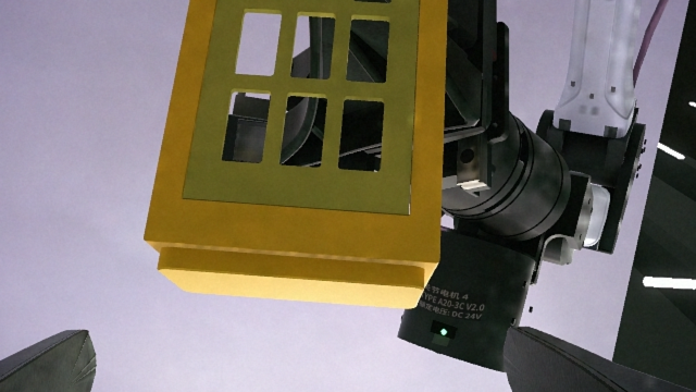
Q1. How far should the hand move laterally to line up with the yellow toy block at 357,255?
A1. right 1.1cm

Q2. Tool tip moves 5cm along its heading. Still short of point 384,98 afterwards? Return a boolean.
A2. false

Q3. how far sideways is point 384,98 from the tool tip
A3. right 1.9cm

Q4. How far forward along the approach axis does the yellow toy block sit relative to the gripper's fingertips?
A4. 0.7cm

